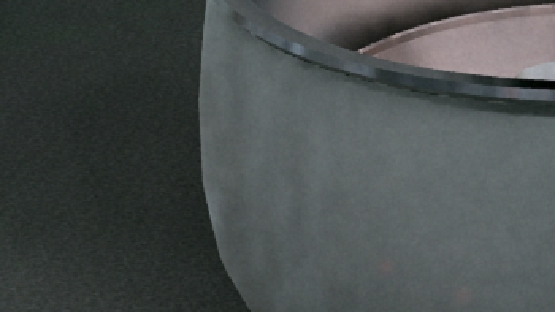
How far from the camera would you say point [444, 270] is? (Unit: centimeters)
51.0 cm
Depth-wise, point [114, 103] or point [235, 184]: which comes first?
point [235, 184]
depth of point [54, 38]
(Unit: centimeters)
89.1 cm
